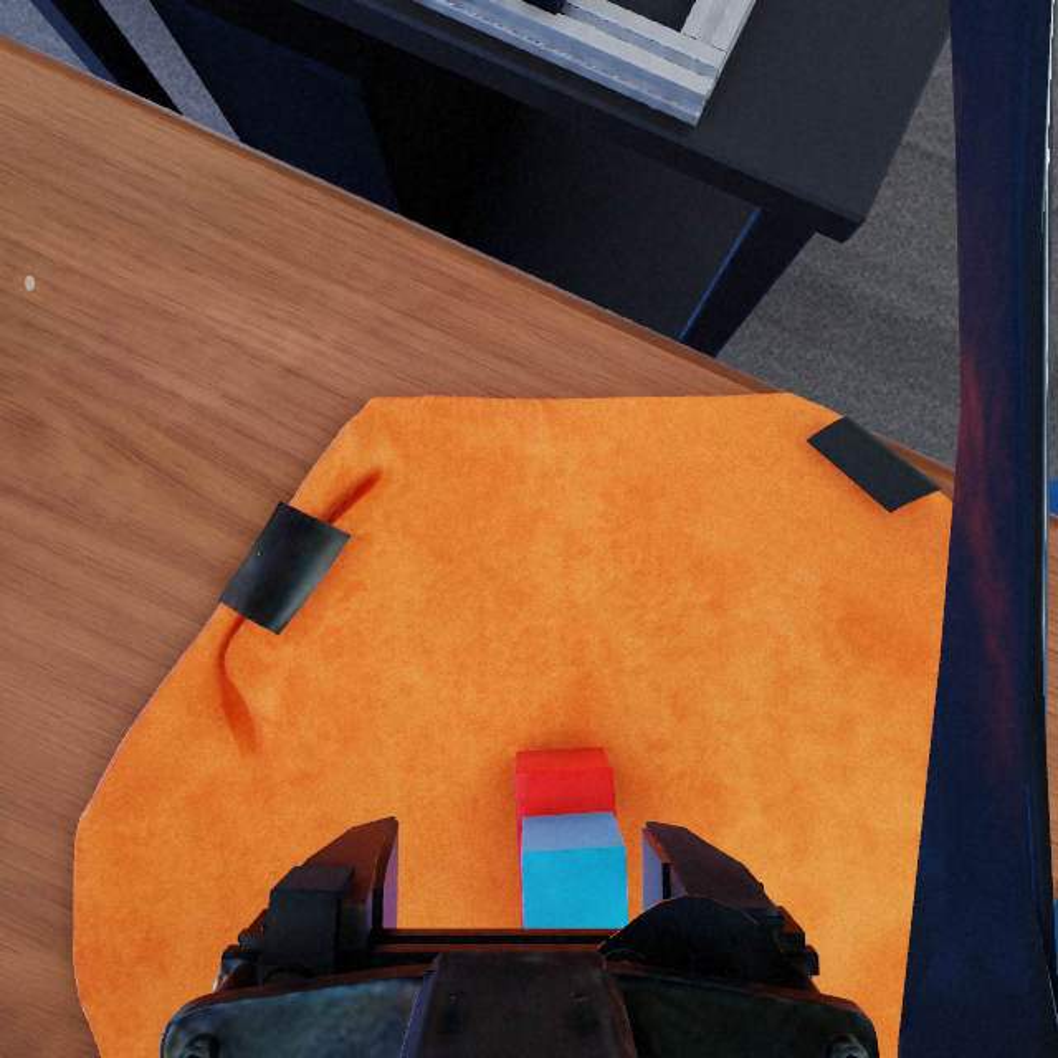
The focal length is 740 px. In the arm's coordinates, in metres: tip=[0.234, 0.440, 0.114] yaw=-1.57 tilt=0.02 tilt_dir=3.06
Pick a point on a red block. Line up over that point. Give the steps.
Red block: pixel (551, 777)
Where the gripper would land: (525, 814)
Gap right in the picture ~ 0.008 m
Gap up in the picture ~ 0.010 m
Picture right, in the arm's axes = (cos(yaw), sin(yaw)) = (cos(-1.57), sin(-1.57)) = (0.001, -1.000)
Picture up, in the arm's axes = (-sin(yaw), cos(yaw)) = (1.000, 0.001)
Move = gap right * picture right + gap up * picture up = 0.008 * (0.001, -1.000) + 0.010 * (1.000, 0.001) = (0.010, -0.008) m
Target = tip + move = (0.234, 0.440) + (0.010, -0.008) = (0.244, 0.432) m
Length of the move = sqrt(0.010**2 + (-0.008)**2) = 0.013 m
Lined up before the move (within 0.02 m)? 0.013 < 0.02, so yes
